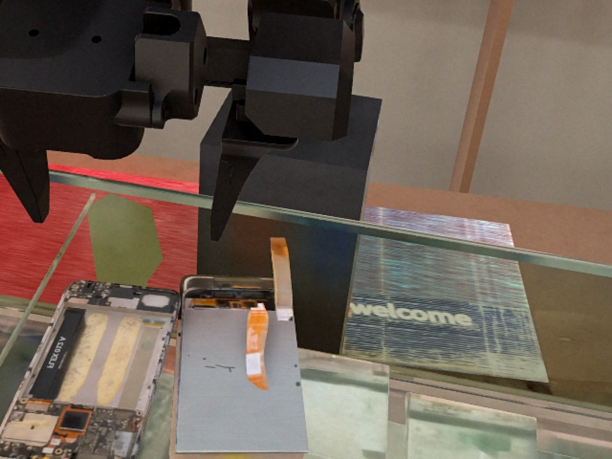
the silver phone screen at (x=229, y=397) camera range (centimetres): 45.8
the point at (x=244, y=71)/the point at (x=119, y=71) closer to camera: point at (x=119, y=71)
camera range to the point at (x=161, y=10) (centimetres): 26.4
